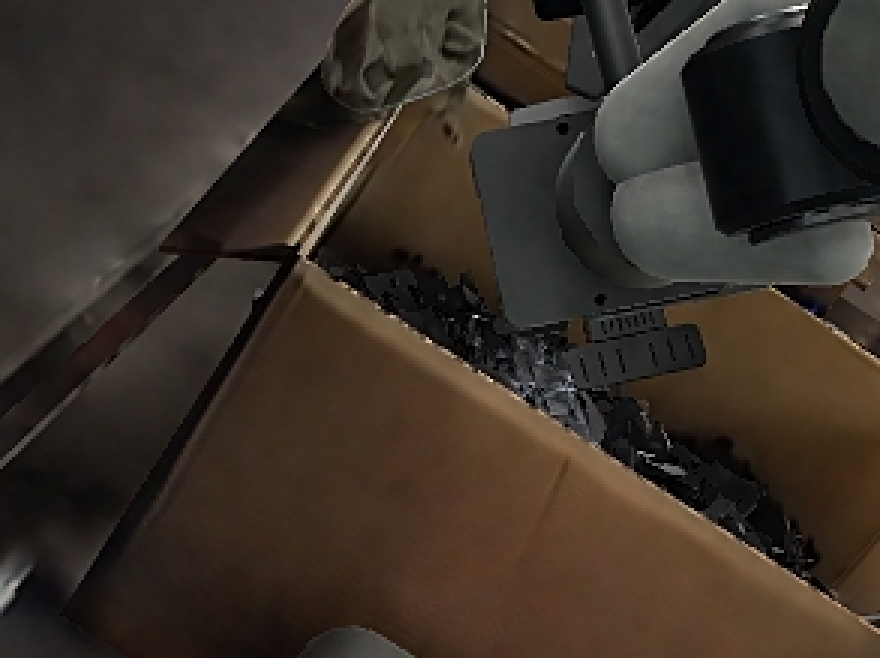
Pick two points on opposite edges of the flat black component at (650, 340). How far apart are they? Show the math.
Physical size ~ 5.0 cm
Endpoints: (567, 358), (699, 331)
Size in pixels = sqrt((699 - 567)**2 + (358 - 331)**2) = 135 px
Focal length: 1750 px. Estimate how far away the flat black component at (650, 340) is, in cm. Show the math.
Distance = focal length * physical size / size in pixels = 1750 * 5.0 / 135 = 64.8 cm
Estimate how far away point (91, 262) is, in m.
1.660
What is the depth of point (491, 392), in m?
1.153
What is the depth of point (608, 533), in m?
1.176
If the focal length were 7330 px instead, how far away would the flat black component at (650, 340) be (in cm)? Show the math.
Distance = focal length * physical size / size in pixels = 7330 * 5.0 / 135 = 271.5 cm
